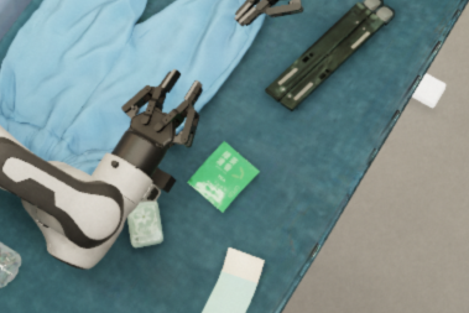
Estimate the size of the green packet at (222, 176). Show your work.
Actual size ≈ 9.6 cm
Endpoints: (204, 197), (241, 156)
Apparent size = sqrt((241 - 204)^2 + (197 - 156)^2) = 55 px
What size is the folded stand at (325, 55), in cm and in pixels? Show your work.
Actual size ≈ 27.2 cm
Endpoints: (277, 101), (383, 2)
Apparent size = sqrt((383 - 277)^2 + (101 - 2)^2) = 145 px
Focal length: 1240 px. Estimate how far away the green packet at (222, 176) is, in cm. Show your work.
Distance = focal length * actual size / apparent size = 1240 * 9.6 / 55 = 216.4 cm
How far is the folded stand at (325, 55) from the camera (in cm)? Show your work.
Distance = focal length * actual size / apparent size = 1240 * 27.2 / 145 = 232.6 cm
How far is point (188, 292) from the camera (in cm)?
208.1
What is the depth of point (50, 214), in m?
1.78
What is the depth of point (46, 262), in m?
2.10
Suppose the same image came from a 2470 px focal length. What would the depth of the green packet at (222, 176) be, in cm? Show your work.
Distance = focal length * actual size / apparent size = 2470 * 9.6 / 55 = 431.1 cm
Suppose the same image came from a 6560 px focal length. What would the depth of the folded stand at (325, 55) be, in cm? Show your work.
Distance = focal length * actual size / apparent size = 6560 * 27.2 / 145 = 1230.6 cm
